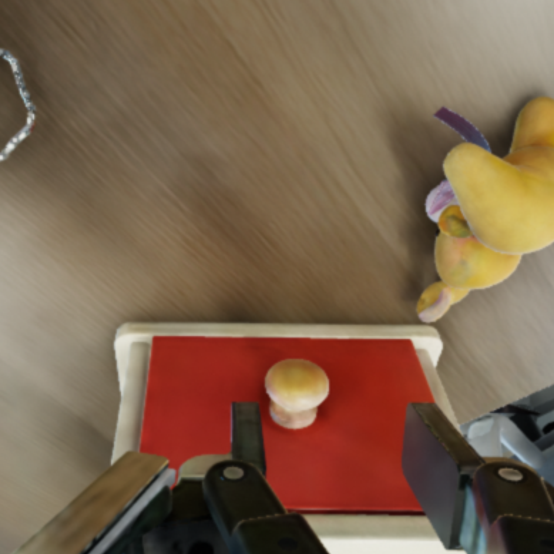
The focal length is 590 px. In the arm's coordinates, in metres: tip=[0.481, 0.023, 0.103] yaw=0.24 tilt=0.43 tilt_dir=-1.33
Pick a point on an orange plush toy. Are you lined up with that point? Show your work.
Orange plush toy: pixel (487, 190)
Going straight down, the gripper lands at: (295, 239)
Gap right in the image ≈ 0.050 m
Gap up in the image ≈ 0.043 m
Image right, in the arm's axes = (cos(yaw), sin(yaw)) = (cos(0.24), sin(0.24)) = (0.971, 0.238)
Image up, in the arm's axes = (-sin(yaw), cos(yaw)) = (-0.238, 0.971)
Move = gap right * image right + gap up * image up = 0.050 * (0.971, 0.238) + 0.043 * (-0.238, 0.971) = (0.038, 0.054) m
Target = tip + move = (0.481, 0.023) + (0.038, 0.054) = (0.519, 0.077) m
Distance to move = sqrt(0.038^2 + 0.054^2) = 0.066 m
Lined up (within 0.02 m)? 0.066 >= 0.02, so no
